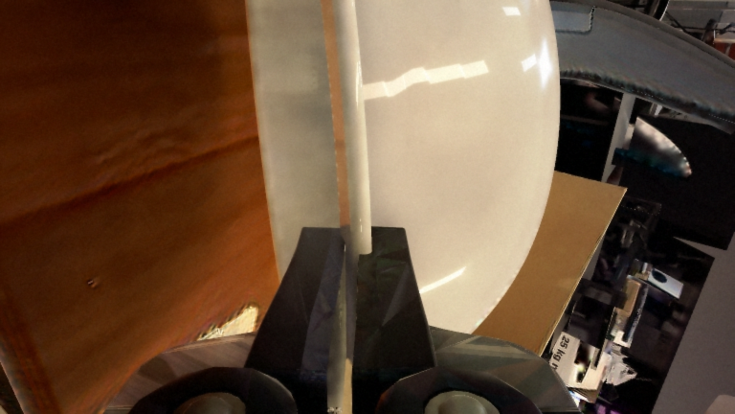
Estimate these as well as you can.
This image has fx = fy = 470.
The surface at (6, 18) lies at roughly 16.9 cm from the camera.
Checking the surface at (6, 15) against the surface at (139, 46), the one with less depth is the surface at (6, 15).
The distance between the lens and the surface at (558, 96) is 10.4 cm.
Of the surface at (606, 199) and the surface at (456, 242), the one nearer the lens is the surface at (456, 242).
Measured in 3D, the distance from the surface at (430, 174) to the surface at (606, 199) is 56.5 cm.
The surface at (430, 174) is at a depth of 7.6 cm.
